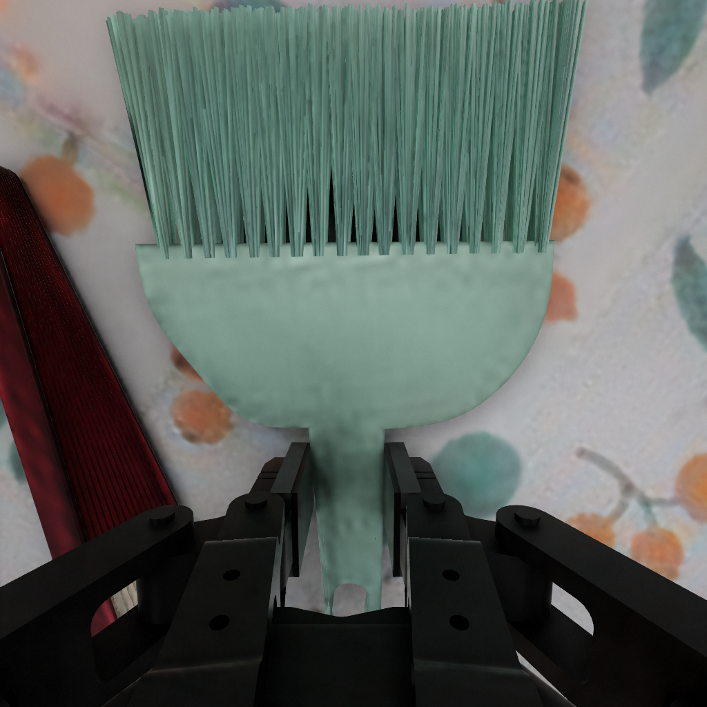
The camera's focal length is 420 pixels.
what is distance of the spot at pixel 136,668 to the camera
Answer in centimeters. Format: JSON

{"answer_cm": 7.6}

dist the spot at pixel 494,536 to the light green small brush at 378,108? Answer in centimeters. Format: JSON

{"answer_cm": 10.8}

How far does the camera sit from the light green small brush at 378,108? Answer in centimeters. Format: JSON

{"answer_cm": 11.1}

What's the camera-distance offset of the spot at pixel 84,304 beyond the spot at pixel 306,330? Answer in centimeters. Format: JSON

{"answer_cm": 2.5}

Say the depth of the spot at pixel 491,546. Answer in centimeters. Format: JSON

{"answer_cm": 8.6}

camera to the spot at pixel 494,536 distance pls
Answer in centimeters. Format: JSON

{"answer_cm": 8.9}

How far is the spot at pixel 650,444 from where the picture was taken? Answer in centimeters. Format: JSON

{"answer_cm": 15.4}

